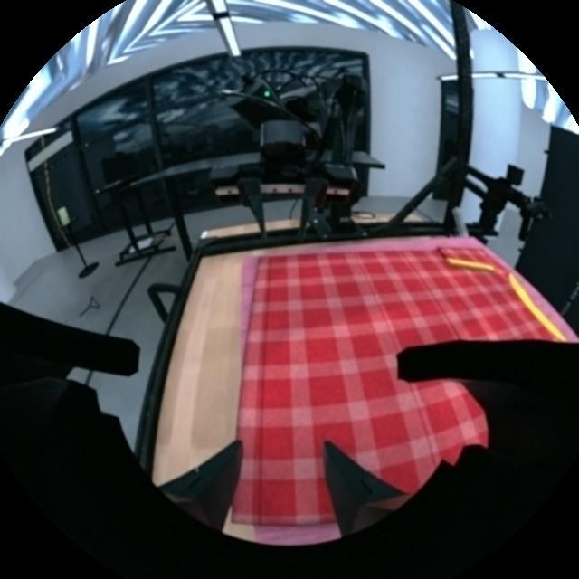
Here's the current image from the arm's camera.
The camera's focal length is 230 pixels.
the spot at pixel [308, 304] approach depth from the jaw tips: 14.3 centimetres
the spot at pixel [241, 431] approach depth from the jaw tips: 4.3 centimetres
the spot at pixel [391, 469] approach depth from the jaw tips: 1.2 centimetres
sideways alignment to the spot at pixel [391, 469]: right: 7.1 centimetres
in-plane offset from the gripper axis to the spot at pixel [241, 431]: left: 3.1 centimetres, down: 1.9 centimetres
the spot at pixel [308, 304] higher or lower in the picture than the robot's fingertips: higher
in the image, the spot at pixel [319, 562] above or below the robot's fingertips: below
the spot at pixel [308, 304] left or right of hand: right
